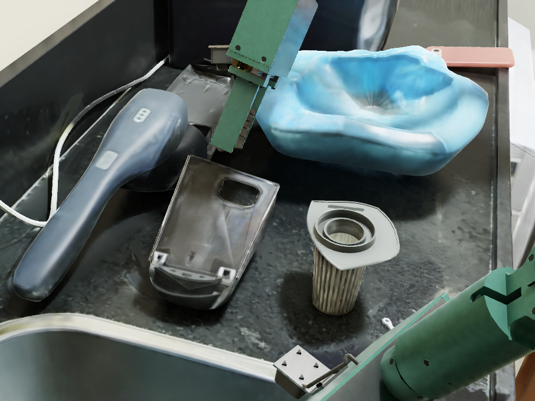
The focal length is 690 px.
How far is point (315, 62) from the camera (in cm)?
89.3
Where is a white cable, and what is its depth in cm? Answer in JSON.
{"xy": [17, 215], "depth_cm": 67.8}
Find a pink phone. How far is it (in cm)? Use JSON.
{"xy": [479, 54], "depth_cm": 122.8}
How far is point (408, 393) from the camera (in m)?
0.40
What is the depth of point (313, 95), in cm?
89.5
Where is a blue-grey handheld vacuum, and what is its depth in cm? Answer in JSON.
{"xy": [195, 99], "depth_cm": 98.0}
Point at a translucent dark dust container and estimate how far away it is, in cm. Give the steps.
Position in the image: (184, 245)
Edges: (184, 306), (236, 170)
Size in pixels = √((236 - 184)² + (306 - 170)²) = 146 px
True size ≈ 15.8 cm
Distance = focal length × true size / size in pixels = 690 × 15.8 / 146 = 74.7 cm
